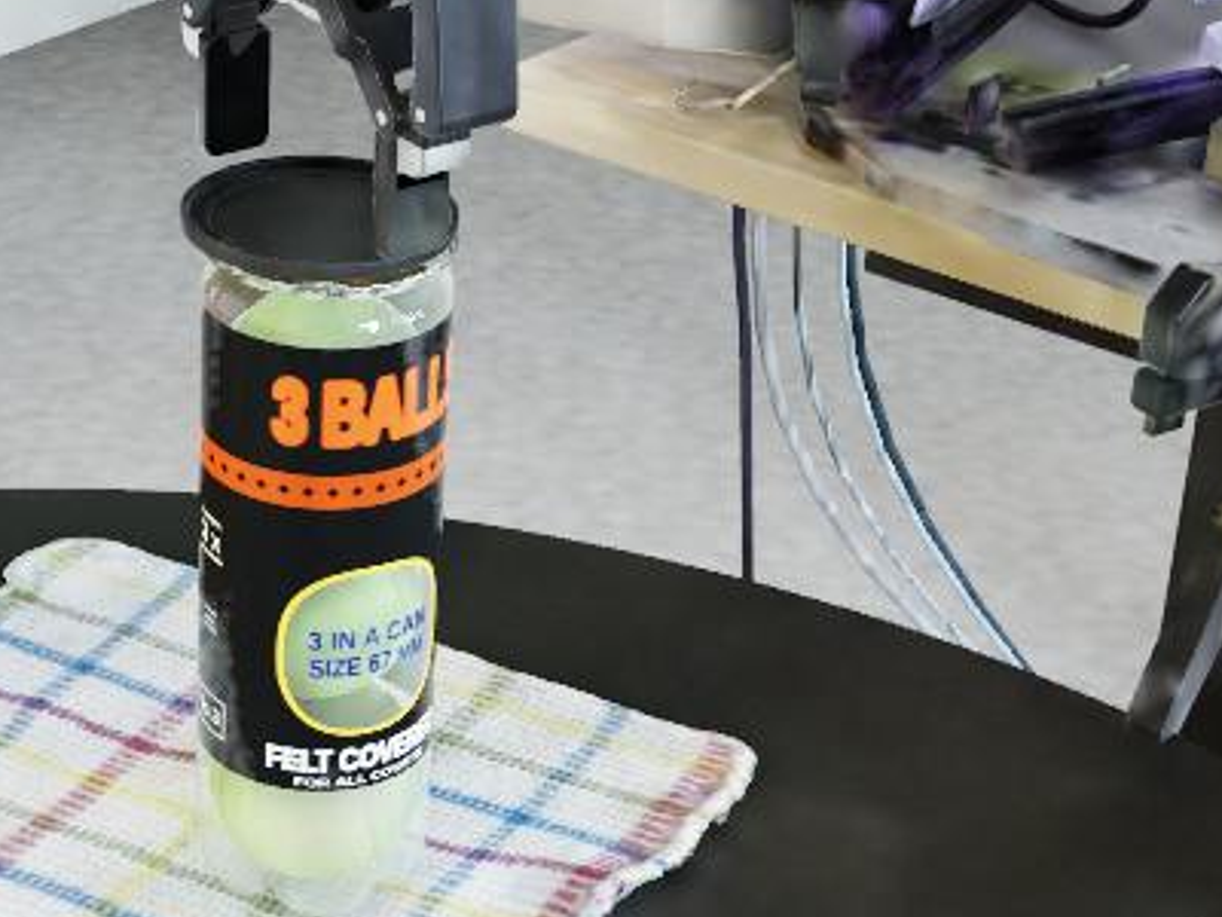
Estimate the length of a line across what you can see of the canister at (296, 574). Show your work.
True size: about 7.2 cm
Opposite edges: (198, 572), (439, 577)
Size in the image = sqrt((439 - 198)^2 + (577 - 572)^2) = 241 px
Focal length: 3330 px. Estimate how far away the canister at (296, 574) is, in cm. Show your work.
Distance from the camera = focal length * true size / size in the image = 3330 * 7.2 / 241 = 99.5 cm
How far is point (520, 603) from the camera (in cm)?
122.5
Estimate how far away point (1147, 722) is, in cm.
114.8
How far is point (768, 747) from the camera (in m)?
1.14
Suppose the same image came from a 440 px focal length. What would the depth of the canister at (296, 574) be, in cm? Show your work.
Distance from the camera = focal length * true size / size in the image = 440 * 7.2 / 241 = 13.1 cm
